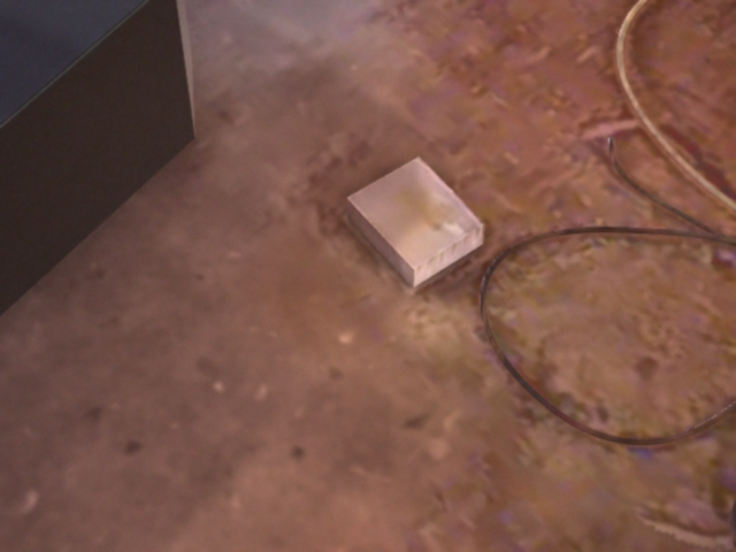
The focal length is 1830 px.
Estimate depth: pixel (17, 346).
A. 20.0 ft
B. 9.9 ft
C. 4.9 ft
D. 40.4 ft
C. 4.9 ft

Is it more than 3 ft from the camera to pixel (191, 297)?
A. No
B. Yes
B. Yes

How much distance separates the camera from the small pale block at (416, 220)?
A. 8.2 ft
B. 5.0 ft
B. 5.0 ft

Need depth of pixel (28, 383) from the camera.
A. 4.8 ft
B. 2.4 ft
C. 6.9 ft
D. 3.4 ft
A. 4.8 ft

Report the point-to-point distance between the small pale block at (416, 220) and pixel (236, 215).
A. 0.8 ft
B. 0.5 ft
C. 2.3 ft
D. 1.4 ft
B. 0.5 ft

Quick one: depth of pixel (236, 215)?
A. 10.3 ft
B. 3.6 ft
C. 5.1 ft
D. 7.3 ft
C. 5.1 ft

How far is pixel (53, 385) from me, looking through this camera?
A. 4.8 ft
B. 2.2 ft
A. 4.8 ft

